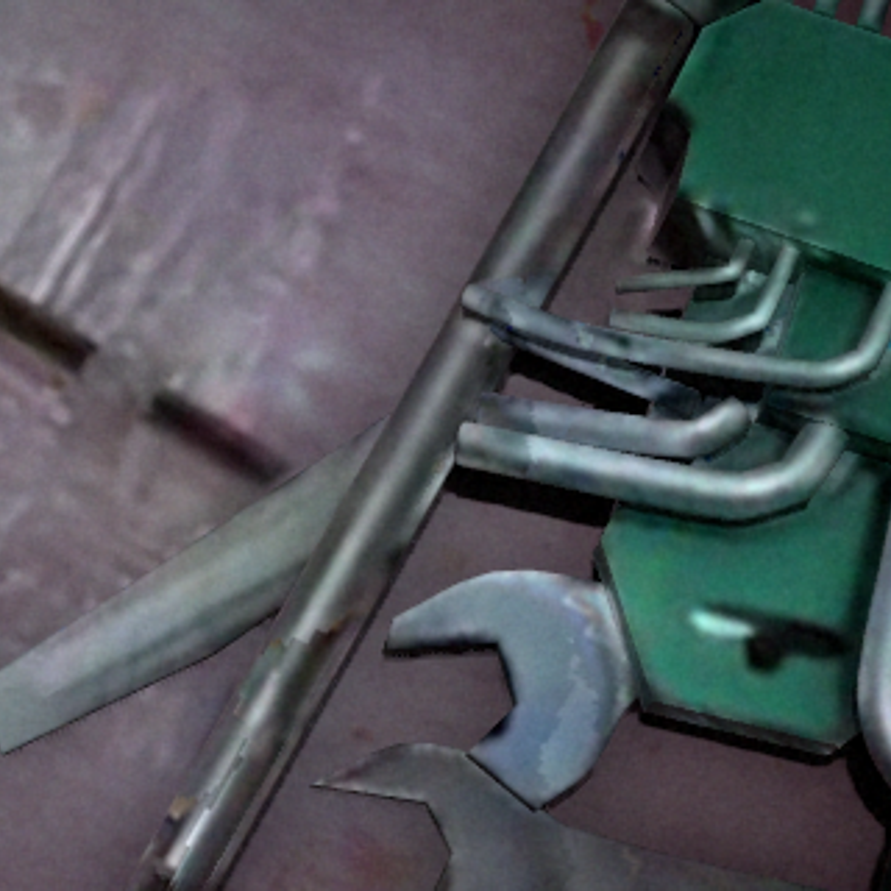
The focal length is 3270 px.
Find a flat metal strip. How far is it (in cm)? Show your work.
Location: (171, 605)
Edges: (177, 554), (233, 640)
Span in the image = sqrt((233 - 177)^2 + (640 - 554)^2) = 103 px
Physical span ≈ 1.3 cm
Depth = focal length * physical span / span in the image = 3270 * 1.3 / 103 = 41.3 cm
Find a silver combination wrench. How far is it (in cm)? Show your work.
Location: (522, 611)
Edges: (462, 582), (601, 753)
Span in the image = sqrt((601 - 462)^2 + (753 - 582)^2) = 220 px
Physical span ≈ 2.7 cm
Depth = focal length * physical span / span in the image = 3270 * 2.7 / 220 = 40.1 cm
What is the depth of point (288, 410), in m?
0.421
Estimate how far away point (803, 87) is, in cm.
40.5
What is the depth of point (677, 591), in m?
0.403
